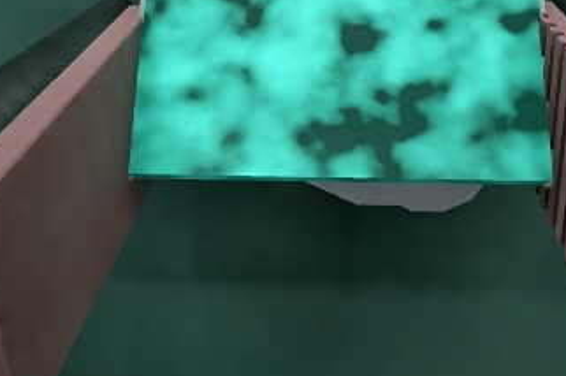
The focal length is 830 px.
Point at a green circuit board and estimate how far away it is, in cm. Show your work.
Pixel: (428, 37)
Endpoints: (140, 34), (539, 39)
Span in pixels = √((539 - 140)² + (39 - 34)²) = 399 px
Actual span ≈ 4.6 cm
Distance = focal length · actual span / span in pixels = 830 · 4.6 / 399 = 9.6 cm
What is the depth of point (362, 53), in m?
0.095
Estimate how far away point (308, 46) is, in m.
0.095
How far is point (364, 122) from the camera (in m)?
0.092
